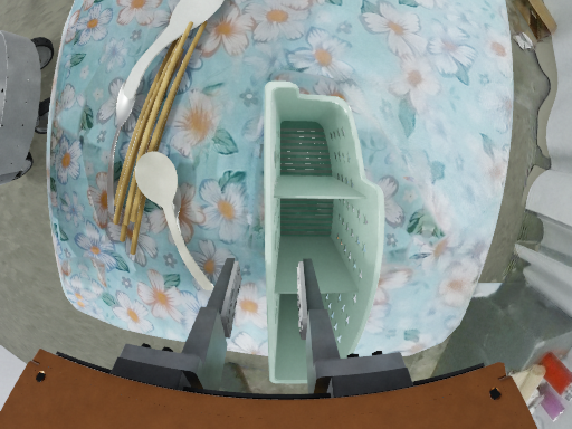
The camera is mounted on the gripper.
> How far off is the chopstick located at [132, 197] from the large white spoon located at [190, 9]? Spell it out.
Two hundred twenty-eight millimetres
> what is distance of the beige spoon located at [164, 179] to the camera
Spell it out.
Two hundred sixty-six millimetres
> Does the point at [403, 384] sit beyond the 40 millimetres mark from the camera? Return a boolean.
True
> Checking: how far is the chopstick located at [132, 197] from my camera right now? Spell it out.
Two hundred seventy-two millimetres
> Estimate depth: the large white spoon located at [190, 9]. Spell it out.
Two hundred twenty-five millimetres
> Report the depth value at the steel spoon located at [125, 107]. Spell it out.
Two hundred fifty-eight millimetres
